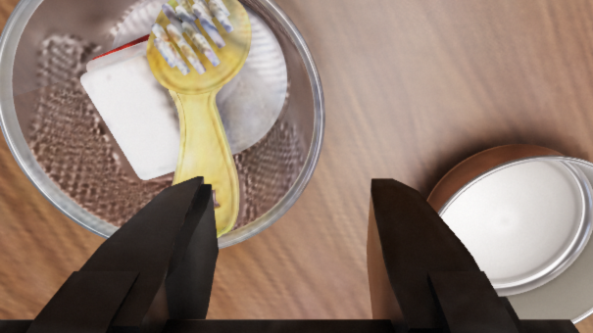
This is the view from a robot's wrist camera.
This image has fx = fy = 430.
Query: distance camera the yellow brush near x=210, y=38
(a) 123 mm
(b) 179 mm
Result: b
Query: For alignment with the yellow brush near x=210, y=38, how should the TCP move across and up or down in its own frame?
(a) left by 37 mm / down by 33 mm
(b) right by 37 mm / down by 33 mm
(c) left by 37 mm / up by 33 mm
(d) right by 37 mm / up by 33 mm
Result: c
Query: Should the hand be moved left or right to match up with the point at x=20, y=272?
(a) right
(b) left
Result: b
Query: how far left-right is the point at x=483, y=74 relative to the hand
(a) left by 86 mm
(b) right by 86 mm
Result: b
Query: Determine the lateral and vertical displacement of the end effector required to align it with the point at x=217, y=8 in the gripper's own frame.
(a) right by 34 mm / down by 45 mm
(b) left by 34 mm / up by 45 mm
(c) left by 34 mm / down by 45 mm
(d) right by 34 mm / up by 45 mm
Result: b
Query: Is the point at x=483, y=74 beyond where the jaws end up after a 220 mm advance along their pointing direction?
(a) Yes
(b) No
Result: b
Query: What advance is still needed to bring the fingertips level with the point at x=217, y=8?
(a) 161 mm
(b) 21 mm
(c) 41 mm
(d) 82 mm
Result: d
